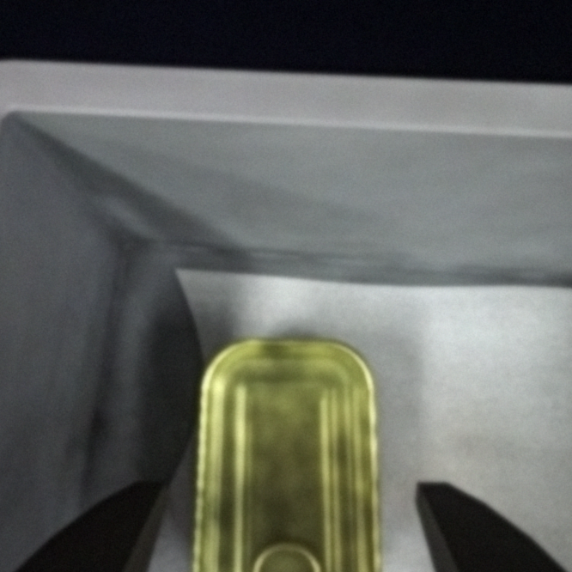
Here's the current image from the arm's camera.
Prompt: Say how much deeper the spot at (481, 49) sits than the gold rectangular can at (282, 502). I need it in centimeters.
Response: 9.8 cm

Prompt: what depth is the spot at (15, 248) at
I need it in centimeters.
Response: 12.8 cm

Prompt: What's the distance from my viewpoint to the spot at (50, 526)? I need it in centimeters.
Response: 16.6 cm

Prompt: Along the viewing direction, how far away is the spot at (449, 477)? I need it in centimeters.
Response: 19.2 cm

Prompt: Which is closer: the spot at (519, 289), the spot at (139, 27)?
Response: the spot at (519, 289)

